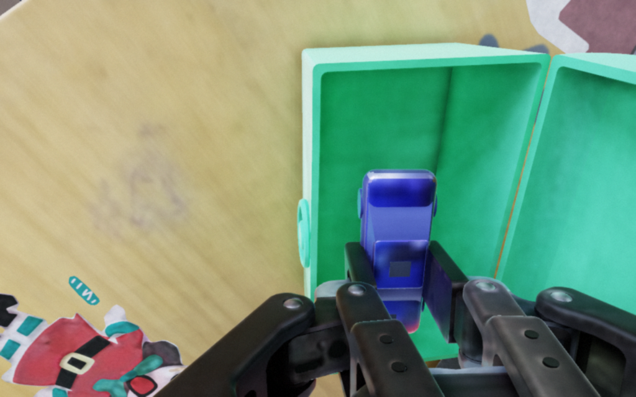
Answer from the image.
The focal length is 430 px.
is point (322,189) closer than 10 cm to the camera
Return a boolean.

False

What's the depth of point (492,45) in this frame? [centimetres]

19.1 cm

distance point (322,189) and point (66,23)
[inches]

4.9 in

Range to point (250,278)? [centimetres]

22.8 cm

